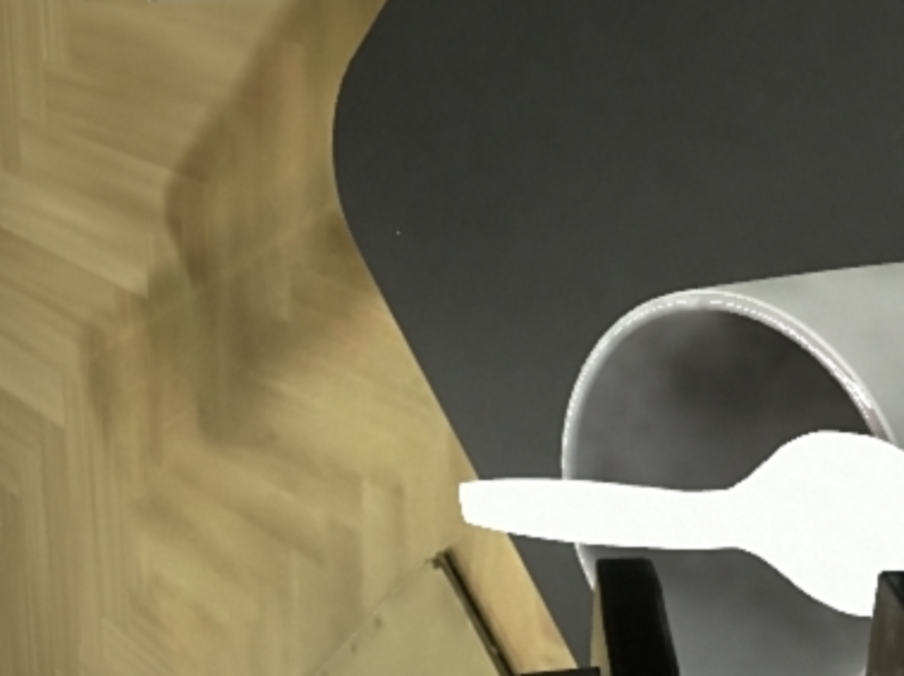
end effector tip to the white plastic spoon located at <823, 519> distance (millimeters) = 69
